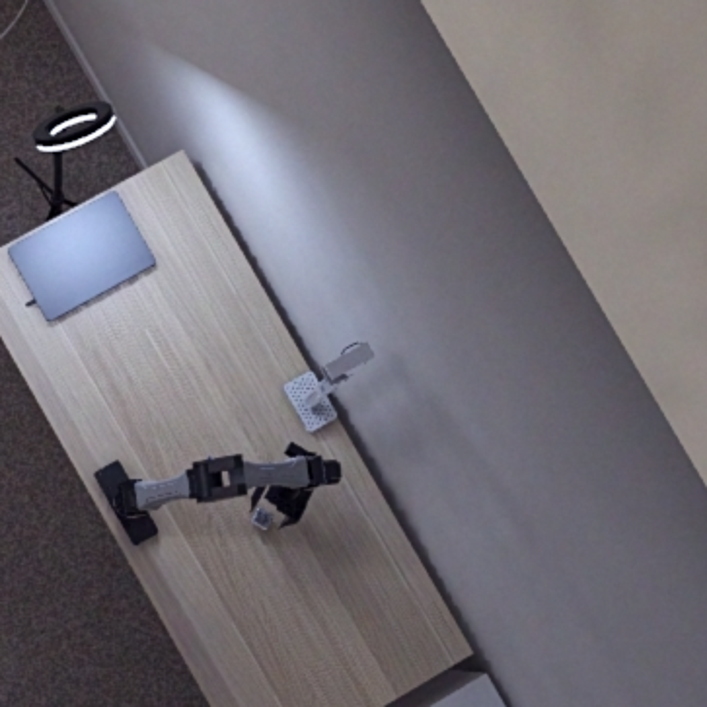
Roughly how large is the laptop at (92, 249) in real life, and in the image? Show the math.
Physical size ≈ 29.8 cm
Opposite edges: (27, 286), (136, 226)
Apparent size = √((136 − 27)² + (286 − 226)²) = 124 px
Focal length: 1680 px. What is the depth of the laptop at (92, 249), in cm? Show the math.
Depth = focal length × physical size / apparent size = 1680 × 29.8 / 124 = 403.7 cm
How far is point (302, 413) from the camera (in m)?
4.020
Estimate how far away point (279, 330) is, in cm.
404.1
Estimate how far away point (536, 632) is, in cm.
349.8
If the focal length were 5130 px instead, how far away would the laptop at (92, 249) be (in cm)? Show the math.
Depth = focal length × physical size / apparent size = 5130 × 29.8 / 124 = 1232.9 cm
